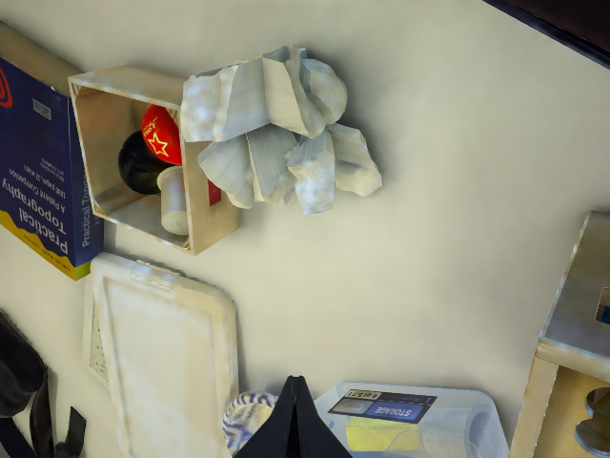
- Distance of the surface at <370, 50> from the lens, in centimetres? Just the number.
= 35.8
- how far behind the crumpled paper located at <294, 128>, depth-wise, is the surface at <229, 368>, in centimetres? Just the number.
= 23.6
- camera to the surface at <111, 78> distance pls
[centimetres] Just the number.
= 44.6
- How far back is the surface at <4, 425> relative to the surface at <203, 393>, as seen by the camera, in centimetres? Just the number.
= 49.2
- How far away does the surface at <9, 339> sit from the point where this was shot, in centimetres? Just the number.
= 88.2
